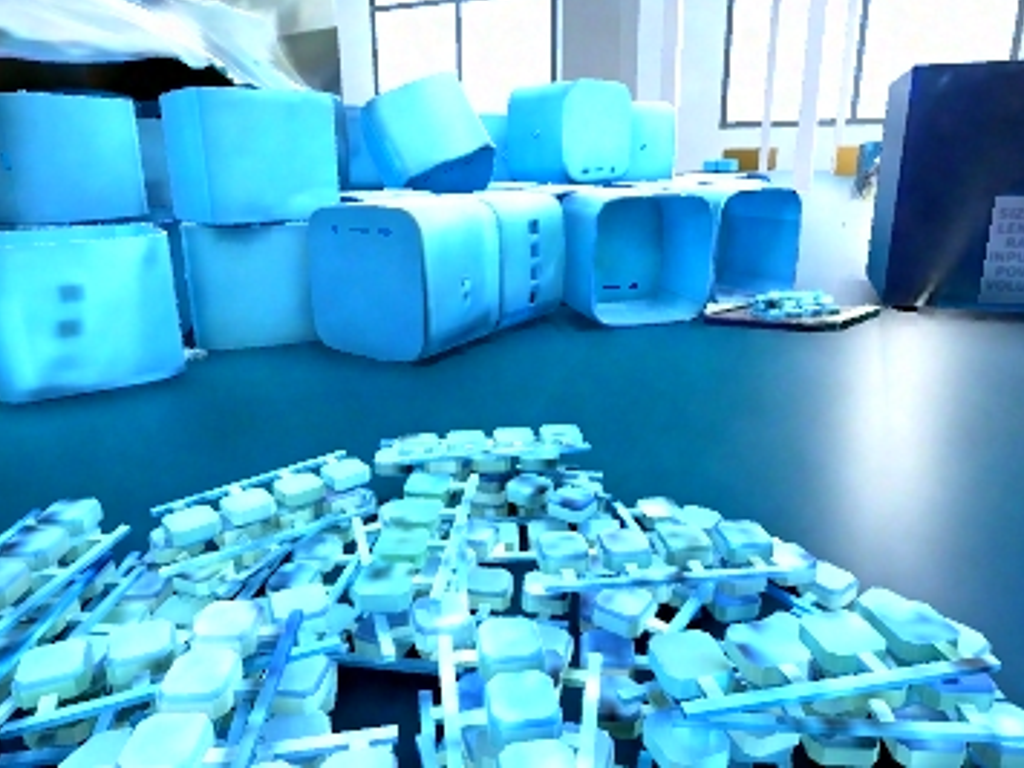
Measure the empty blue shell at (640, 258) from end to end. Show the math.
Real span ~ 8.6 cm
Endpoints: (566, 258), (711, 258)
Apparent span = 711 - 566 = 145 px
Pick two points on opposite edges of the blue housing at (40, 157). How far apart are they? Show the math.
Real span ~ 6.5 cm
Endpoints: (40, 92), (40, 224)
Apparent span = 224 - 92 = 132 px
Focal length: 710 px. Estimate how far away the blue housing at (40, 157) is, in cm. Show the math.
Distance = focal length * real span / apparent span = 710 * 6.5 / 132 = 35.0 cm
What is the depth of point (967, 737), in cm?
10.5
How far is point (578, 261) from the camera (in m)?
0.419
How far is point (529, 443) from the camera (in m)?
0.195
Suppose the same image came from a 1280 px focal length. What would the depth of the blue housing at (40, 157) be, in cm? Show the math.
Distance = focal length * real span / apparent span = 1280 * 6.5 / 132 = 63.0 cm
